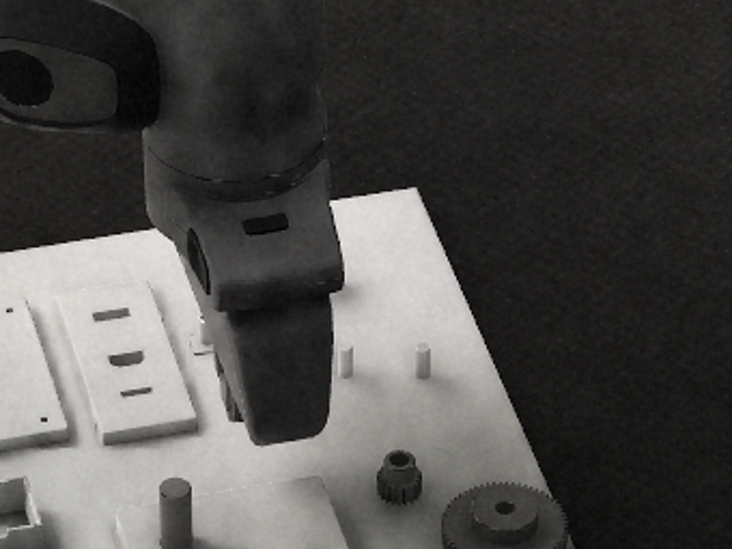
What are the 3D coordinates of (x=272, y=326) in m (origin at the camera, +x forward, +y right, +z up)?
(2.184, -0.044, -0.024)

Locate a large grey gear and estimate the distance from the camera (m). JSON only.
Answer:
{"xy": [494, 543], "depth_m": 2.294}

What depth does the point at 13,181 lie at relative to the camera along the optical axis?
254.9cm

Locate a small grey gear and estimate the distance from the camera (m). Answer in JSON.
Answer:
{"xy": [395, 489], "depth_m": 2.327}

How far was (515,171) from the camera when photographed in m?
2.558

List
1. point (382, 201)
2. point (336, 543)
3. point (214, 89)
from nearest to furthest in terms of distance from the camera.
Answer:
point (214, 89) < point (336, 543) < point (382, 201)

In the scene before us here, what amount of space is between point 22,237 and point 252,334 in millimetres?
357

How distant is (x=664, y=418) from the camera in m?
2.396

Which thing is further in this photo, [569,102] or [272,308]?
[569,102]

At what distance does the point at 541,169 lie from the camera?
2.559m

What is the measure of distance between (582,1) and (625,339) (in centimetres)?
30.5

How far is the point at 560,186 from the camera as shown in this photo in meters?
2.547

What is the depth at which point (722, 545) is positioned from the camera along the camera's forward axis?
2.319 metres

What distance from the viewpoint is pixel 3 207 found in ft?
8.305

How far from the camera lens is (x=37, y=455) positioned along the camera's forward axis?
7.746 feet

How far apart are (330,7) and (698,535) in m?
0.489

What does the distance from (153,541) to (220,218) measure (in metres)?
0.193

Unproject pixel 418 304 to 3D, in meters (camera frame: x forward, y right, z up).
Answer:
(2.456, 0.028, -0.016)

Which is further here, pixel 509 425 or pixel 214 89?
pixel 509 425
